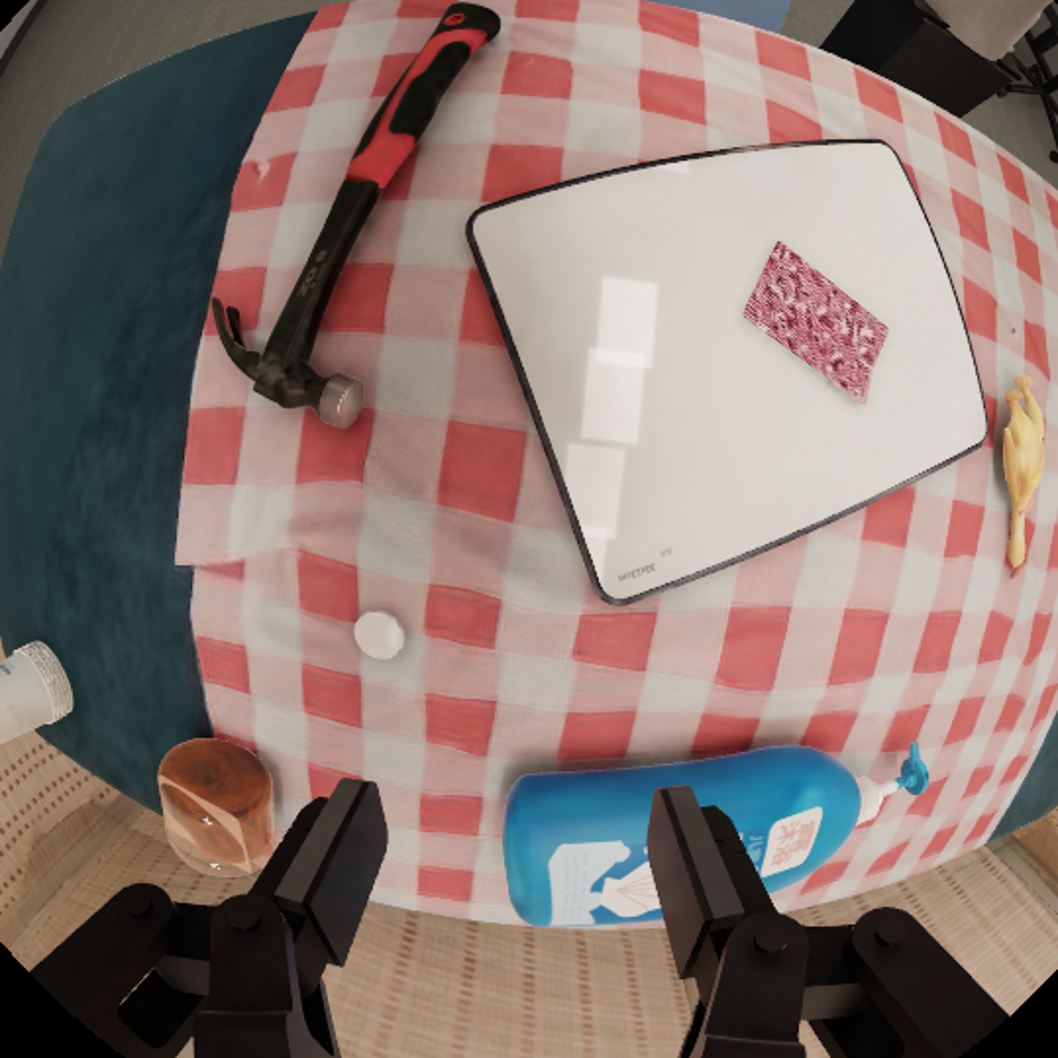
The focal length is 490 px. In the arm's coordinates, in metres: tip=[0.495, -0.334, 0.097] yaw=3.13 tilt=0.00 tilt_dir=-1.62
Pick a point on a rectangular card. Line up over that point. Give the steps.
Rectangular card: pixel (846, 348)
Spot straight below the gripper: (530, 588)
Gap right in the picture ≈ 0.182 m
Gap up in the picture ≈ 0.134 m
Picture right, in the arm's axes = (cos(yaw), sin(yaw)) = (cos(3.13), sin(3.13)) = (-1.000, 0.012)
Picture up, in the arm's axes = (-sin(yaw), cos(yaw)) = (-0.012, -1.000)
Move = gap right × picture right + gap up × picture up = 0.182 × (-1.000, 0.012) + 0.134 × (-0.012, -1.000) = (-0.184, -0.132) m
Goal = tip + move = (0.495, -0.334) + (-0.184, -0.132) = (0.311, -0.466) m
Length of the move = √((-0.184)² + (-0.132)²) = 0.226 m
Lined up to begin with (within 0.02 m)? 0.226 ≥ 0.02, so no
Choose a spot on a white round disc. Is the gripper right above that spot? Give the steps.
White round disc: pixel (371, 638)
Spot straight below the gripper: (530, 588)
Gap right in the picture ≈ -0.089 m
Gap up in the picture ≈ -0.029 m
Picture right, in the arm's axes = (cos(yaw), sin(yaw)) = (cos(3.13), sin(3.13)) = (-1.000, 0.012)
Picture up, in the arm's axes = (-sin(yaw), cos(yaw)) = (-0.012, -1.000)
Move = gap right × picture right + gap up × picture up = -0.089 × (-1.000, 0.012) + (-0.029) × (-0.012, -1.000) = (0.089, 0.028) m
Goal = tip + move = (0.495, -0.334) + (0.089, 0.028) = (0.584, -0.306) m
Length of the move = √(0.089² + 0.028²) = 0.093 m
Lined up (within 0.02 m)? 0.093 ≥ 0.02, so no
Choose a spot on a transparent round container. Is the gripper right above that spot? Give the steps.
Transparent round container: pixel (252, 784)
Spot straight below the gripper: (530, 588)
Gap right in the picture ≈ -0.182 m
Gap up in the picture ≈ -0.136 m
Picture right, in the arm's axes = (cos(yaw), sin(yaw)) = (cos(3.13), sin(3.13)) = (-1.000, 0.012)
Picture up, in the arm's axes = (-sin(yaw), cos(yaw)) = (-0.012, -1.000)
Move = gap right × picture right + gap up × picture up = -0.182 × (-1.000, 0.012) + (-0.136) × (-0.012, -1.000) = (0.184, 0.134) m
Goal = tip + move = (0.495, -0.334) + (0.184, 0.134) = (0.679, -0.200) m
Length of the move = √(0.184² + 0.134²) = 0.228 m
Lined up (within 0.02 m)? 0.228 ≥ 0.02, so no
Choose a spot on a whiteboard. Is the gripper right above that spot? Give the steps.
Whiteboard: pixel (597, 267)
Spot straight below the gripper: (530, 588)
Gap right in the picture ≈ 0.035 m
Gap up in the picture ≈ 0.168 m
Picture right, in the arm's axes = (cos(yaw), sin(yaw)) = (cos(3.13), sin(3.13)) = (-1.000, 0.012)
Picture up, in the arm's axes = (-sin(yaw), cos(yaw)) = (-0.012, -1.000)
Move = gap right × picture right + gap up × picture up = 0.035 × (-1.000, 0.012) + 0.168 × (-0.012, -1.000) = (-0.037, -0.168) m
Goal = tip + move = (0.495, -0.334) + (-0.037, -0.168) = (0.458, -0.502) m
Length of the move = √((-0.037)² + (-0.168)²) = 0.172 m
Lined up (within 0.02 m)? 0.172 ≥ 0.02, so no
